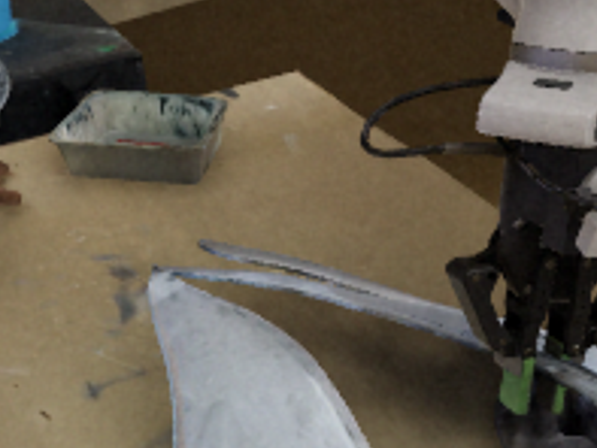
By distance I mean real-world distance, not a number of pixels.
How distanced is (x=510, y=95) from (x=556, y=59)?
1.60 inches

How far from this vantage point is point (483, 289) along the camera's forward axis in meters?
0.738

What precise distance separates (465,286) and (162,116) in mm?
742

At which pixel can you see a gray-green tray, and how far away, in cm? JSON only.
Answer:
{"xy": [186, 140], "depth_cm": 140.0}

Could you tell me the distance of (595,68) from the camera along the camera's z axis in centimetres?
69.2

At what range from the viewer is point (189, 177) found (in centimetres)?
130.7

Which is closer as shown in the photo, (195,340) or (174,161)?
(195,340)

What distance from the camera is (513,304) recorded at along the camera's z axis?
30.26 inches

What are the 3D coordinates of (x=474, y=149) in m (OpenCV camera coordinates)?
(0.102, -0.043, 0.722)

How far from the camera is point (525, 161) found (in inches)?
27.86

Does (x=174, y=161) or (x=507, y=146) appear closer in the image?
(x=507, y=146)

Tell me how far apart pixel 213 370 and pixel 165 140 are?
1.903 ft

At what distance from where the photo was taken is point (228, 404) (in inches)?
33.67

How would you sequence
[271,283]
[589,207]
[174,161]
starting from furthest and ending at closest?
[174,161] → [271,283] → [589,207]

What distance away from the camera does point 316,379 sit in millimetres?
854

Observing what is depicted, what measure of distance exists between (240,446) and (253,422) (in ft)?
0.063

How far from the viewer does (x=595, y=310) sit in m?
0.794

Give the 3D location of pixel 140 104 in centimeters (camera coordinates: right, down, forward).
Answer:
(-18.6, -14.1, 141.3)
